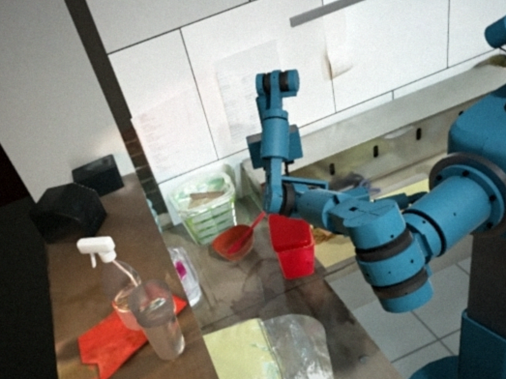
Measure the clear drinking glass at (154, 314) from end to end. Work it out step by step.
True size: about 17.0 cm
Opposite edges: (144, 282), (169, 359)
Apparent size = sqrt((169 - 144)^2 + (359 - 282)^2) = 81 px
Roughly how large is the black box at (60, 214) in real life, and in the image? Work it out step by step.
True size: about 20.0 cm
Opposite edges: (33, 222), (102, 204)
Apparent size = sqrt((102 - 33)^2 + (222 - 204)^2) = 71 px
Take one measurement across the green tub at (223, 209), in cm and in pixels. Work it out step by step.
True size: about 20.5 cm
Opposite edges: (182, 222), (235, 188)
Apparent size = sqrt((235 - 182)^2 + (222 - 188)^2) = 63 px
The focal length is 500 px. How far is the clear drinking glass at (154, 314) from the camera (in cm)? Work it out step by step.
Distance from the camera = focal length * true size / apparent size = 500 * 17.0 / 81 = 104.9 cm
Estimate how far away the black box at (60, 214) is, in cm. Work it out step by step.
Distance from the camera = focal length * true size / apparent size = 500 * 20.0 / 71 = 140.8 cm
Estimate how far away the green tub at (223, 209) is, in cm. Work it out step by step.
Distance from the camera = focal length * true size / apparent size = 500 * 20.5 / 63 = 162.7 cm
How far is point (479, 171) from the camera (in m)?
0.88
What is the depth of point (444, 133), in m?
1.76
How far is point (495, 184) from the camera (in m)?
0.87
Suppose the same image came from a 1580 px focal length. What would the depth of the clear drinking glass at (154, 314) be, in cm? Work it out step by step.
Distance from the camera = focal length * true size / apparent size = 1580 * 17.0 / 81 = 331.6 cm
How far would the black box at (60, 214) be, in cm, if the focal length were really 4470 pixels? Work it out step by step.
Distance from the camera = focal length * true size / apparent size = 4470 * 20.0 / 71 = 1259.2 cm
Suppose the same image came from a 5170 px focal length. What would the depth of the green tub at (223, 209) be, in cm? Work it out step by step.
Distance from the camera = focal length * true size / apparent size = 5170 * 20.5 / 63 = 1682.3 cm
